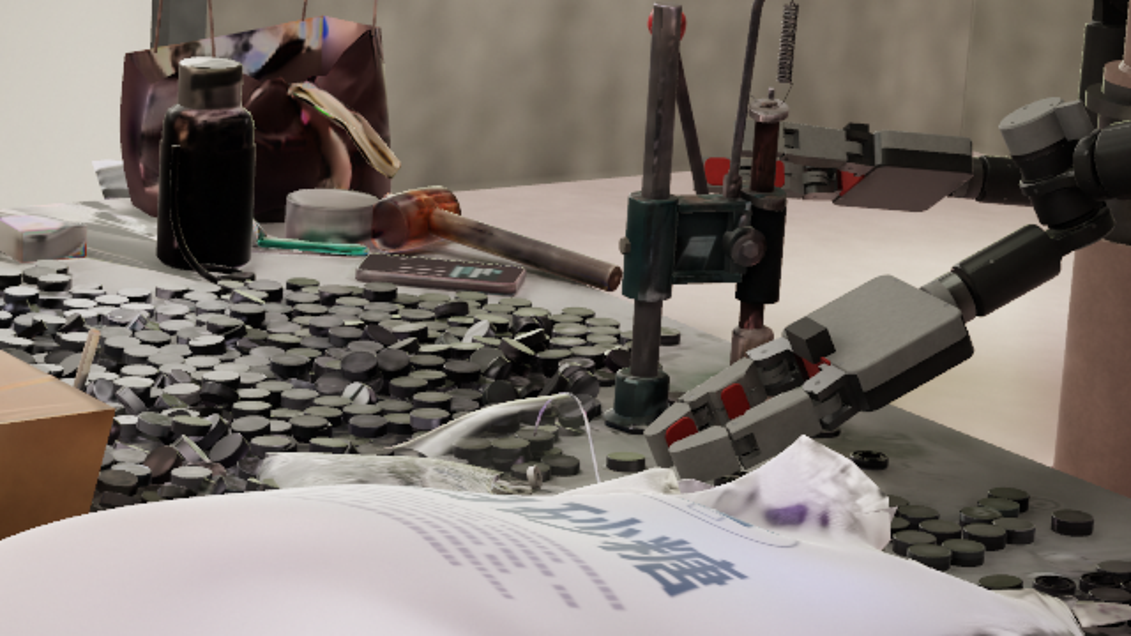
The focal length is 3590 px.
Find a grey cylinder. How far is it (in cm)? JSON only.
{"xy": [306, 205], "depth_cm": 377.8}
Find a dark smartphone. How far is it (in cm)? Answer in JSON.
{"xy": [435, 280], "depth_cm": 365.5}
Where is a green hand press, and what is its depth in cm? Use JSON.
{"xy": [736, 228], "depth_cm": 317.6}
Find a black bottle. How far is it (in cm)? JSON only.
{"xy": [198, 227], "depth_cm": 365.3}
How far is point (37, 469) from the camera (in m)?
2.675
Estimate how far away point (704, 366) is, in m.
3.428
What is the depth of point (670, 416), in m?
3.012
